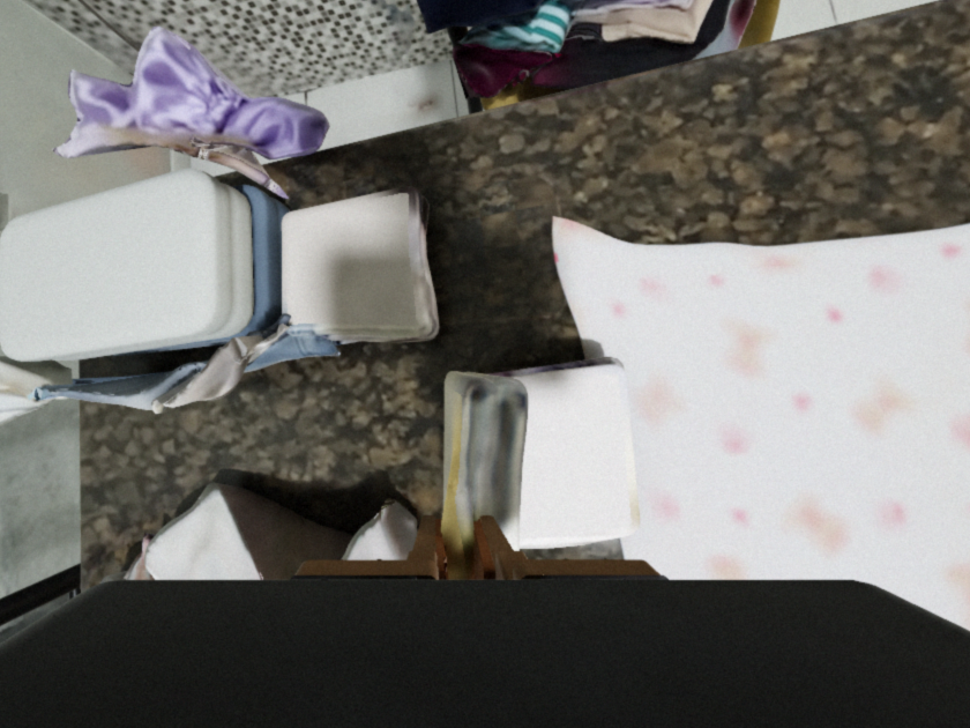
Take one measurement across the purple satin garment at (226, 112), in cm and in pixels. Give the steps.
Real size ~ 15.8 cm
Endpoints: (68, 84), (326, 131)
Size in pixels = sqrt((326 - 68)**2 + (131 - 84)**2) = 262 px
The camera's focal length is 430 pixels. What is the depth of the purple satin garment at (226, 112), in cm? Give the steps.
Distance = focal length * real size / size in pixels = 430 * 15.8 / 262 = 25.9 cm
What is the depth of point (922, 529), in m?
0.25
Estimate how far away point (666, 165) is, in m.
0.30
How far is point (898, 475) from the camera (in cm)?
25.1
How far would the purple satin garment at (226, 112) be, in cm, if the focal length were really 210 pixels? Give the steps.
Distance = focal length * real size / size in pixels = 210 * 15.8 / 262 = 12.7 cm
